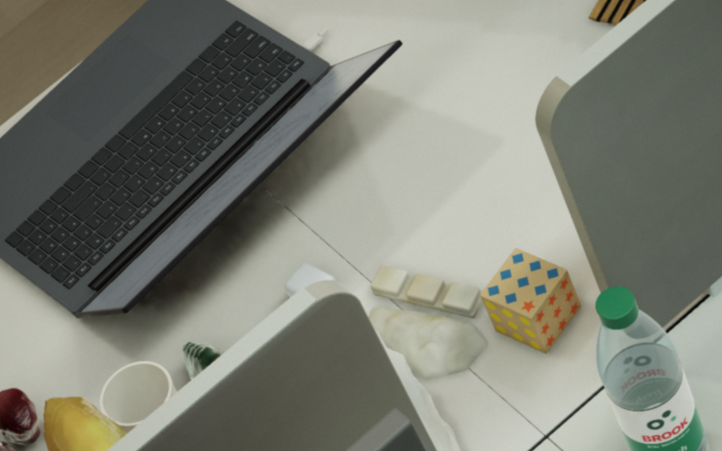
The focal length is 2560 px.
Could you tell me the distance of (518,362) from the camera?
221.5cm

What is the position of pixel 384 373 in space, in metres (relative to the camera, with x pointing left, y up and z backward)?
(-0.018, -0.114, -1.967)

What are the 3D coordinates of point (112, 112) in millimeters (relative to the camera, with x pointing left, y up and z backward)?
(245, 112, -2522)

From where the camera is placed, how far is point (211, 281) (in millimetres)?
2372

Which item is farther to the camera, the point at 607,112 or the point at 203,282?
the point at 203,282

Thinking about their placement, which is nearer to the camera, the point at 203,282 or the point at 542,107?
the point at 542,107

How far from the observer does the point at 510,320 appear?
2199mm

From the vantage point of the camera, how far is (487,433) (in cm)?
218.0

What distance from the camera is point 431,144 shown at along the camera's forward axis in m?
2.393

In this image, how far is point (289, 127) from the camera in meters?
2.337

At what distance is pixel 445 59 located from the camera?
96.52 inches

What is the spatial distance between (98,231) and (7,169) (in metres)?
0.144

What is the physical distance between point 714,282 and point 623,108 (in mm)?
265

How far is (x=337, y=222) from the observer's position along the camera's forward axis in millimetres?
2370

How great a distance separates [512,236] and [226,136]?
322 millimetres

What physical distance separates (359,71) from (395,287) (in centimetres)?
19.7
